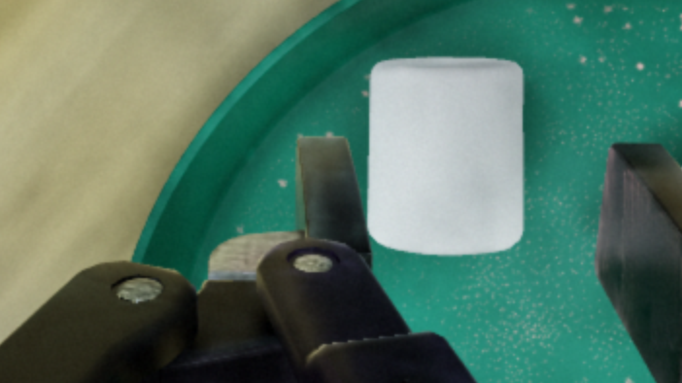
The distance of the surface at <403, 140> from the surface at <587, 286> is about 0.06 meters.
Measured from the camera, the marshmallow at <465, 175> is 0.20 meters away.
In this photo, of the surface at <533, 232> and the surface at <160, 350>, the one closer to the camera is the surface at <160, 350>.
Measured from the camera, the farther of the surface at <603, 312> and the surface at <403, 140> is the surface at <603, 312>.
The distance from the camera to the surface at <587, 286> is 0.23 meters.
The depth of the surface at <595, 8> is 0.22 meters.
